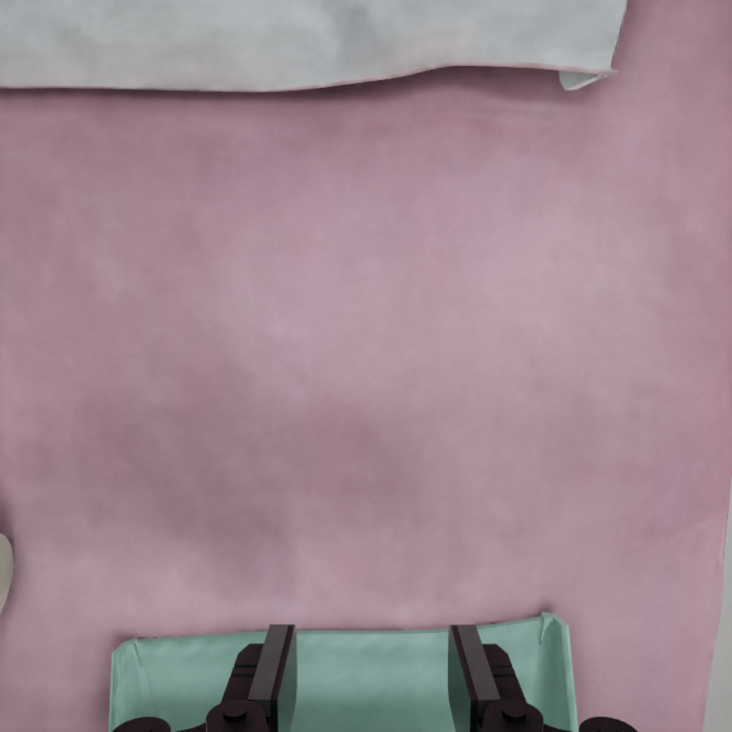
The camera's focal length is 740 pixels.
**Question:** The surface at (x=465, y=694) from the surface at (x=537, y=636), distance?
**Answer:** The distance is about 6.6 centimeters.

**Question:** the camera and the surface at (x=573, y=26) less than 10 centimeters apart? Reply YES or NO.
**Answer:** NO

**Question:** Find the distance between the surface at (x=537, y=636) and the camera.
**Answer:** Estimated at 22.7 centimeters.

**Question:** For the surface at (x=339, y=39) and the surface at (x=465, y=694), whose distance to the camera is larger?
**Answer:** The surface at (x=339, y=39) is farther.

